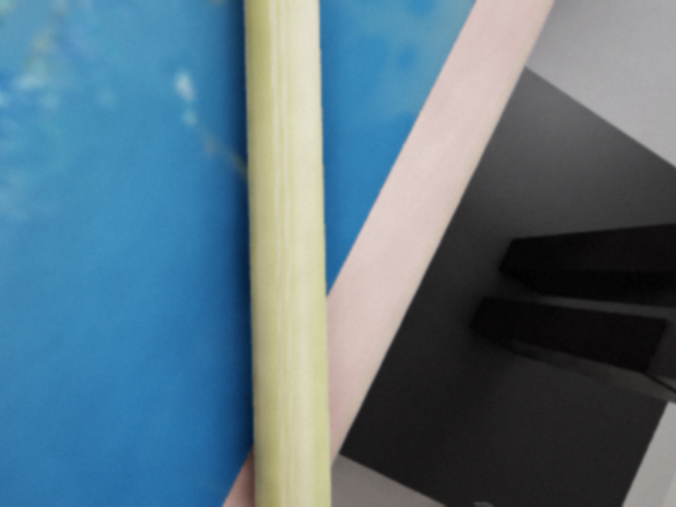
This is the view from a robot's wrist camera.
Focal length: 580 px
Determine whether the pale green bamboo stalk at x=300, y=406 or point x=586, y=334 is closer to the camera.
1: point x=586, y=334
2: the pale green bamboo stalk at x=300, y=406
2
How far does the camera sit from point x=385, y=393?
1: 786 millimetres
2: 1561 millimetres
1
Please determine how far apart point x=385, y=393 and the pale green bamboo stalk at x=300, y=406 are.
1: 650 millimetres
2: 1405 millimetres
1
